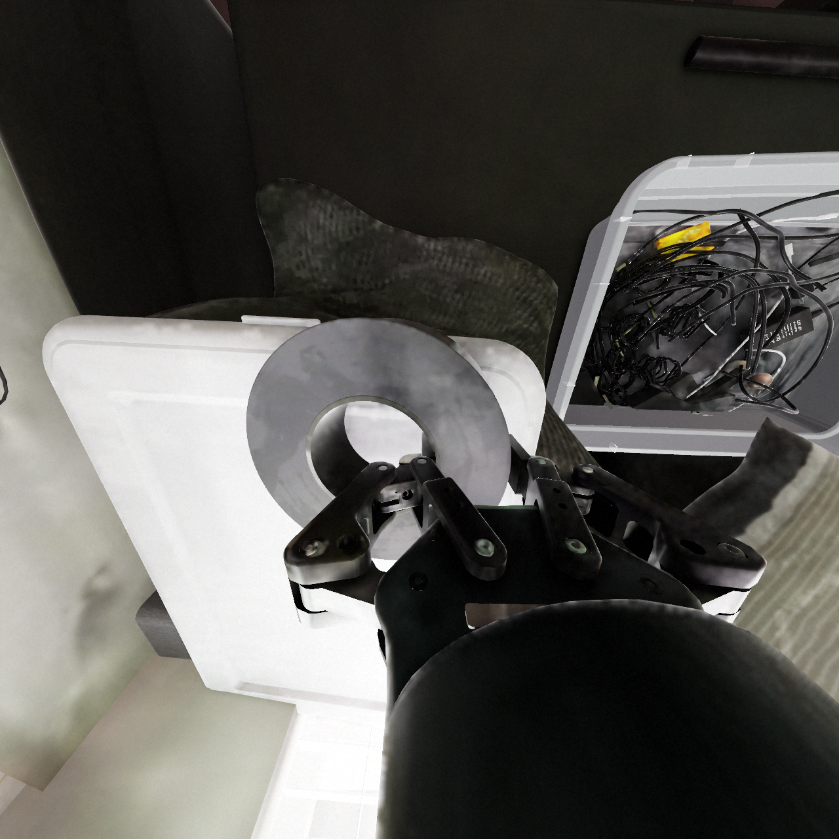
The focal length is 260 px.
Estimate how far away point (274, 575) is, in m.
0.31
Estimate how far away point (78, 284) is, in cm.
32.6
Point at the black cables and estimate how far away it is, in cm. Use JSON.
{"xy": [771, 331], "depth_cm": 46.3}
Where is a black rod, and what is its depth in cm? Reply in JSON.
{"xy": [827, 61], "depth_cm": 33.7}
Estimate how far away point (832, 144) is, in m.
0.39
